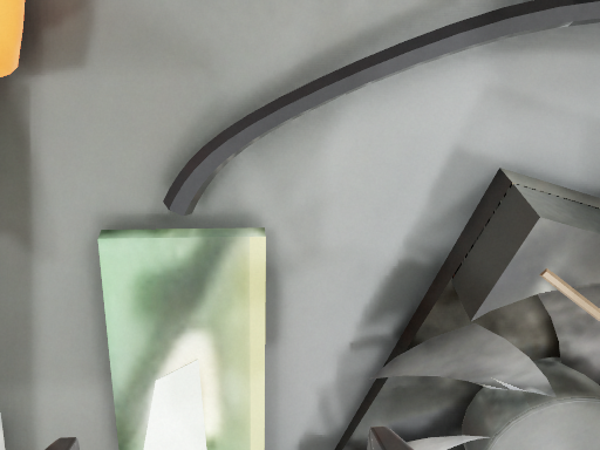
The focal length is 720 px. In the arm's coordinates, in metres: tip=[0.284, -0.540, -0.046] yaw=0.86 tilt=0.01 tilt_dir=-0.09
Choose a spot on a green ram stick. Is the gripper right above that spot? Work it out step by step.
Green ram stick: at (212, 362)
Going straight down, the gripper lands at: (227, 359)
Offset right in the picture: about -0.002 m
Offset up in the picture: about -0.001 m
Picture right, in the arm's axes = (cos(yaw), sin(yaw)) = (cos(0.86), sin(0.86)) = (0.652, 0.758)
Picture up, in the arm's axes = (-sin(yaw), cos(yaw)) = (-0.758, 0.652)
Move = offset right * picture right + offset up * picture up = -0.002 * (0.652, 0.758) + (-0.001) * (-0.758, 0.652) = (-0.001, -0.002) m
Target = tip + move = (0.284, -0.540) + (-0.001, -0.002) = (0.283, -0.542) m
Distance to move = sqrt((-0.001)^2 + (-0.002)^2) = 0.002 m
Lined up (within 0.02 m)? 0.002 < 0.02, so yes
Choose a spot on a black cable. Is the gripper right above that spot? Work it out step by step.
Black cable: at (393, 65)
Going straight down, the gripper lands at: (227, 359)
Offset right in the picture: about 0.028 m
Offset up in the picture: about 0.060 m
Picture right, in the arm's axes = (cos(yaw), sin(yaw)) = (cos(0.86), sin(0.86)) = (0.652, 0.758)
Picture up, in the arm's axes = (-sin(yaw), cos(yaw)) = (-0.758, 0.652)
Move = offset right * picture right + offset up * picture up = 0.028 * (0.652, 0.758) + 0.060 * (-0.758, 0.652) = (-0.027, 0.060) m
Target = tip + move = (0.284, -0.540) + (-0.027, 0.060) = (0.257, -0.480) m
Distance to move = sqrt((-0.027)^2 + 0.060^2) = 0.066 m
Lined up (within 0.02 m)? 0.066 >= 0.02, so no
